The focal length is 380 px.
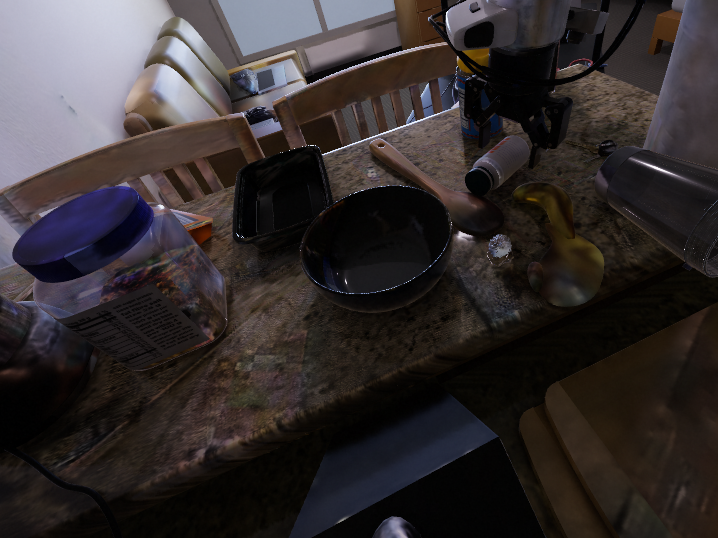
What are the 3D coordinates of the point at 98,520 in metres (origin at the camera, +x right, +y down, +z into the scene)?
(-0.230, 0.226, 0.400)

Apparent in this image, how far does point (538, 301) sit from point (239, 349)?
1.131ft

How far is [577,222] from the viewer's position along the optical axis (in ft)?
1.467

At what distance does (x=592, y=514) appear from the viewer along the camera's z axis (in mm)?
342

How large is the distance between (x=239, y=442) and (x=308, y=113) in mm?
635

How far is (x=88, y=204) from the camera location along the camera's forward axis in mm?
430

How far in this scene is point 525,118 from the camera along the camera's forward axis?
1.453ft

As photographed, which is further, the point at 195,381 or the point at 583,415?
the point at 195,381

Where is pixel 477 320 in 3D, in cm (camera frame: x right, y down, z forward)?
(13.4, 5.4, 40.0)

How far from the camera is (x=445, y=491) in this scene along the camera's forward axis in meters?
0.227

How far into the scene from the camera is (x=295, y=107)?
30.73 inches

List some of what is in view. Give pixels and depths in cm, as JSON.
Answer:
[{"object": "black tray", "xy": [262, 203], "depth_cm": 66.5}, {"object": "dark bowl", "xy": [411, 234], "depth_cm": 50.0}, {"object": "clear glass", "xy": [711, 201], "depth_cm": 30.6}]

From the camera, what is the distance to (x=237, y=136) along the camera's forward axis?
78.5 cm

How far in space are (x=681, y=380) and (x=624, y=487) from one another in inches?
5.35

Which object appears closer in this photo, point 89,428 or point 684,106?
point 684,106

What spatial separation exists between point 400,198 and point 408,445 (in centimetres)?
30.2

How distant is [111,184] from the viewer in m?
0.826

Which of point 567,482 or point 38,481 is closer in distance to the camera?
point 567,482
